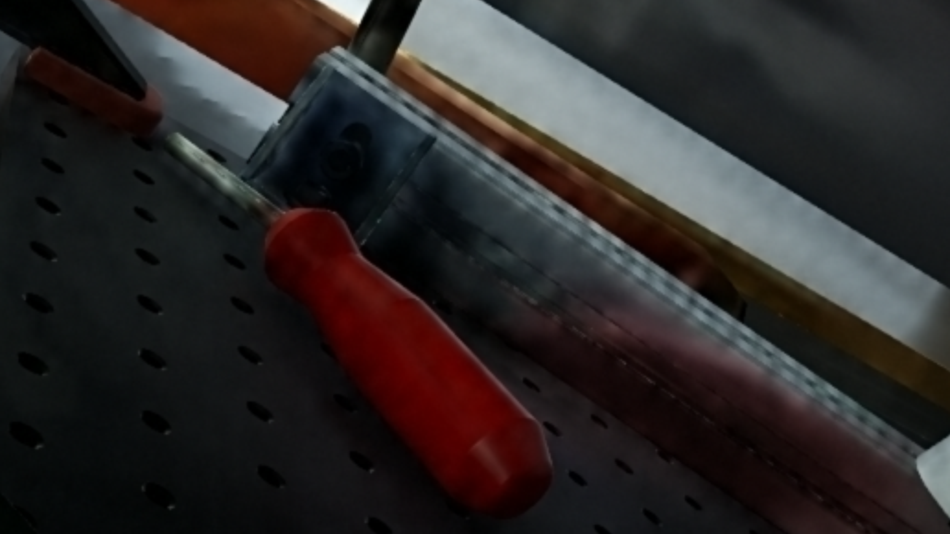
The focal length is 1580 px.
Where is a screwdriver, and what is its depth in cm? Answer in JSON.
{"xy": [369, 330], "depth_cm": 35.7}
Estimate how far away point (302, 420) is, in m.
0.335
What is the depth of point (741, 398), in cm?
46.8
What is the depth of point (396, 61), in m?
0.777
